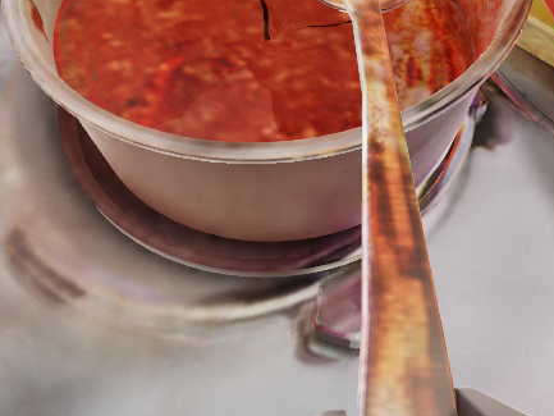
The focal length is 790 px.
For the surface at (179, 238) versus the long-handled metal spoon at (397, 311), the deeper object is the surface at (179, 238).
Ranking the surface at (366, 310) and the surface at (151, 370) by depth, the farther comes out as the surface at (151, 370).
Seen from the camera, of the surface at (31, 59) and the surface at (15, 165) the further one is the surface at (15, 165).
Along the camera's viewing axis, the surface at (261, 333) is 27.6 centimetres out.
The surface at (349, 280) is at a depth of 27.1 centimetres.
